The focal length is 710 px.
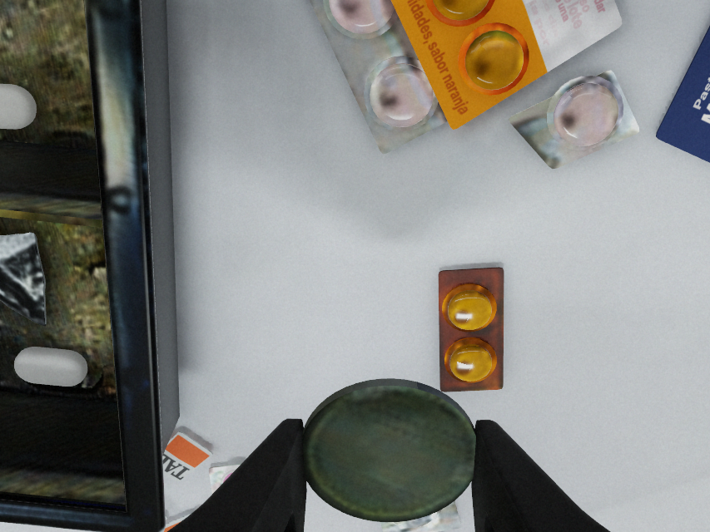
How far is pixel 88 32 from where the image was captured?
10.2 centimetres

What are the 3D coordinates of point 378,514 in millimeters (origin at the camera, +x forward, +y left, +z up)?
(119, -4, -42)

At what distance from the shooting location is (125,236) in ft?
0.381

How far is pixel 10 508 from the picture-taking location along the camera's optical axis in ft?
0.480

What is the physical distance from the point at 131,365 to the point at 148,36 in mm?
58

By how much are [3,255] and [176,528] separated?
3.91 inches

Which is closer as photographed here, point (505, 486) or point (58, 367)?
point (505, 486)

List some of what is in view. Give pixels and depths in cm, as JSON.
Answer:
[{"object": "dark orange blister pack", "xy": [474, 307], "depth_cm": 15.2}, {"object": "white pill", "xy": [67, 361], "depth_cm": 16.2}, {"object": "pink pill", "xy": [600, 102], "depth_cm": 13.1}, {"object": "dark green disc", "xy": [365, 448], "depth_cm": 11.2}]

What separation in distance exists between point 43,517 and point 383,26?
0.393ft

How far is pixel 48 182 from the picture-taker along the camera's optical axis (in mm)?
128

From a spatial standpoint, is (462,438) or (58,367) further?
(58,367)

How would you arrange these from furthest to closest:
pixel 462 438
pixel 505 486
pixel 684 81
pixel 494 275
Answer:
pixel 494 275
pixel 684 81
pixel 462 438
pixel 505 486

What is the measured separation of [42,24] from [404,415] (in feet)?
0.320

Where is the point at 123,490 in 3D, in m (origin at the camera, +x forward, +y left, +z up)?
(0.149, 0.049, -0.047)

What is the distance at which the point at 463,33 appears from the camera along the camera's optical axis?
0.127 meters

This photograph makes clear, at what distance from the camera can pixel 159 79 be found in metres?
0.132

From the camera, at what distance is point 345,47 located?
0.132 m

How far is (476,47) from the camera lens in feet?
0.412
